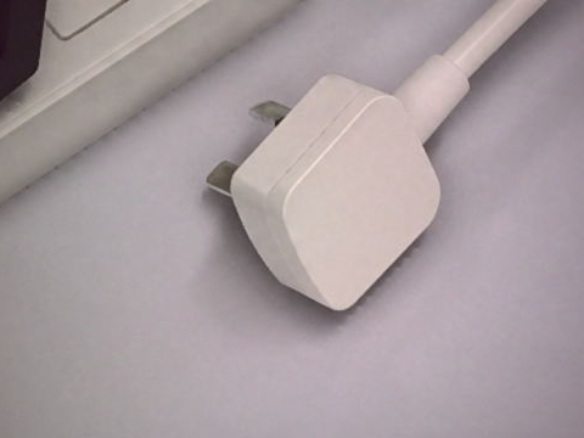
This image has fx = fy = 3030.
what depth is pixel column 94, row 99 at
Tell me briefly. 0.602 metres or so.
distance camera pixel column 507, row 129
Answer in a sentence. The camera is 0.618 metres from pixel column 507, row 129.
Next, the distance between pixel column 94, row 99 and pixel column 522, row 118. Answer in a sentence. I get 0.088 metres.
What's the camera's distance to pixel column 522, row 118? Answer in a sentence. The camera is 0.620 metres from pixel column 522, row 118.
Let me know the depth of pixel column 59, row 20. Tell me briefly. Around 0.599 metres.
